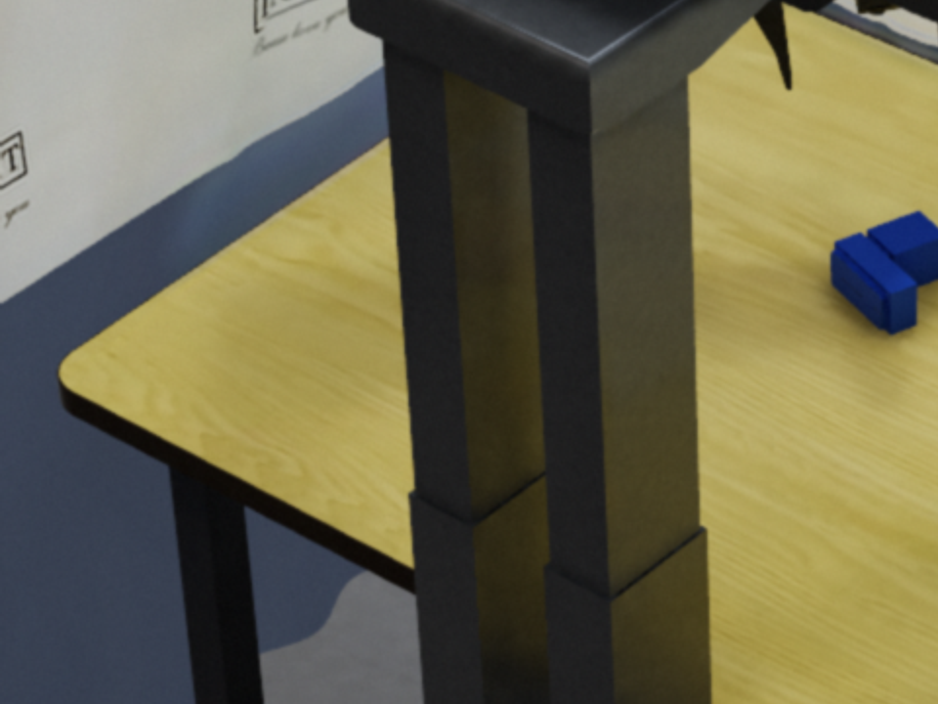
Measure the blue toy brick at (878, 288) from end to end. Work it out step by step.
Actual size ~ 7.0 cm
Endpoints: (834, 248), (916, 323)
Size in pixels = sqrt((916 - 834)**2 + (323 - 248)**2) = 111 px
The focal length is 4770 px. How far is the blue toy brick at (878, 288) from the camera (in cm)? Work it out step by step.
Distance from the camera = focal length * actual size / size in pixels = 4770 * 7.0 / 111 = 300.8 cm
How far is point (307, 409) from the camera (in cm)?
284.9
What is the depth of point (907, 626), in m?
2.682
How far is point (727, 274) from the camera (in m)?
2.952
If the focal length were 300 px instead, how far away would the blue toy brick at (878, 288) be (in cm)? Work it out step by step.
Distance from the camera = focal length * actual size / size in pixels = 300 * 7.0 / 111 = 18.9 cm
